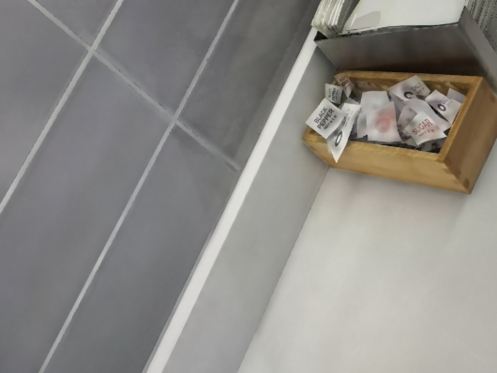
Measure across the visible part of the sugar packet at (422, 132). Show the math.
True size ~ 2.4 cm
Opposite edges: (414, 140), (435, 122)
Size in the image = sqrt((435 - 414)**2 + (140 - 122)**2) = 28 px
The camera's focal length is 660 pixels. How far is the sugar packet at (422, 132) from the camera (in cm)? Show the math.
Distance = focal length * true size / size in the image = 660 * 2.4 / 28 = 56.6 cm
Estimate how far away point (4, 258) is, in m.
0.512
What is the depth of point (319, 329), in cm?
64.2
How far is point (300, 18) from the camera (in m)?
0.705
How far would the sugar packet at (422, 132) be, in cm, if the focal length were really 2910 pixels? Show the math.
Distance = focal length * true size / size in the image = 2910 * 2.4 / 28 = 249.4 cm
